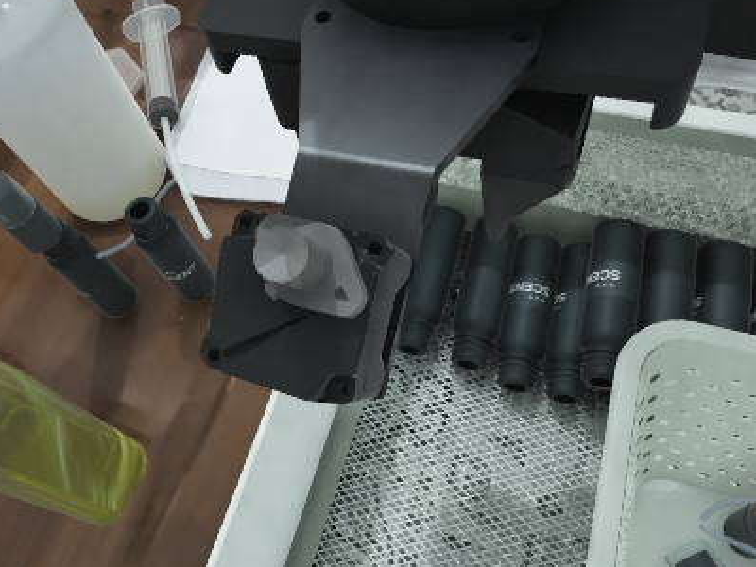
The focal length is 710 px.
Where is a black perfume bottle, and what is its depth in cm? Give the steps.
Pixel: (528, 318)
Endpoints: (514, 392), (540, 232)
Apparent span = √((540 - 514)² + (392 - 232)²) = 162 px
Physical span ≈ 8.2 cm
Distance = focal length · physical span / apparent span = 710 · 8.2 / 162 = 35.9 cm
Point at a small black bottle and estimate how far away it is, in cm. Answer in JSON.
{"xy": [186, 265], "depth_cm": 37.6}
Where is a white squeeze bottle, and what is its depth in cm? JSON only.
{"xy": [70, 85], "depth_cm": 35.7}
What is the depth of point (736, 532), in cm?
29.2
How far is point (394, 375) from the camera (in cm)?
36.2
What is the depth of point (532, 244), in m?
0.36
